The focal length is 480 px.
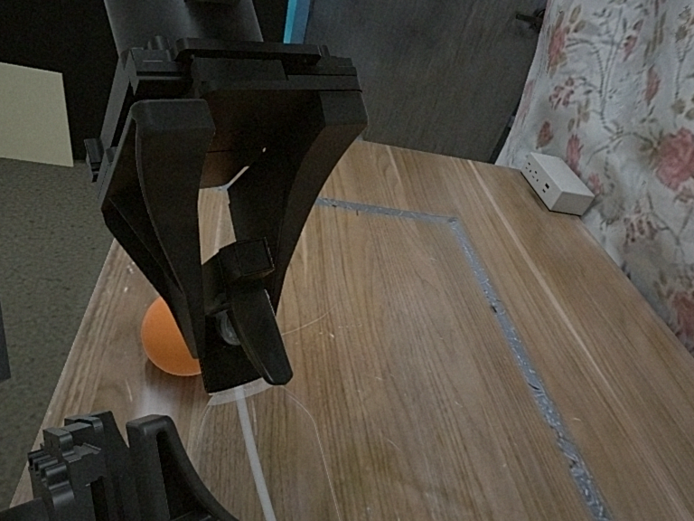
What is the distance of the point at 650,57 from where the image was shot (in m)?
0.679

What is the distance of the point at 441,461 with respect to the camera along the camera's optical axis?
418 mm

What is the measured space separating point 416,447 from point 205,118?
0.366 meters

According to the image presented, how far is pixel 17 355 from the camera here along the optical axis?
131.4 centimetres

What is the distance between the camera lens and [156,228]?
165 millimetres

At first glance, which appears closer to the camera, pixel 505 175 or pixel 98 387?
pixel 98 387

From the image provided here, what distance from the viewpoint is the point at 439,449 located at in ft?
1.398

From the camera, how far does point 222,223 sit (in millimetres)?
588

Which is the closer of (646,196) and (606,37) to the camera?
(646,196)

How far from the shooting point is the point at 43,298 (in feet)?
4.851

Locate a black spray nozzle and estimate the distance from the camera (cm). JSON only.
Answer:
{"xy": [239, 352], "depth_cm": 21.4}

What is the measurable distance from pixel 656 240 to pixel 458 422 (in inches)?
15.85

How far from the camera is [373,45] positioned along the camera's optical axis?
1.937 m

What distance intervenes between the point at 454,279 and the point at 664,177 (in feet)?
0.995

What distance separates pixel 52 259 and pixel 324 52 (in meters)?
1.739

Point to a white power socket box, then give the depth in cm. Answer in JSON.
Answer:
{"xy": [555, 197], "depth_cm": 82.5}

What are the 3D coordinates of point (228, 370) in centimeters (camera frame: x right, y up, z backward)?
(-5.3, -4.9, -21.2)

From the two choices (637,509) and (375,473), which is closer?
(375,473)

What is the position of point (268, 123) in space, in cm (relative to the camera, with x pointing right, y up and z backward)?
(-2.9, 5.1, -17.8)
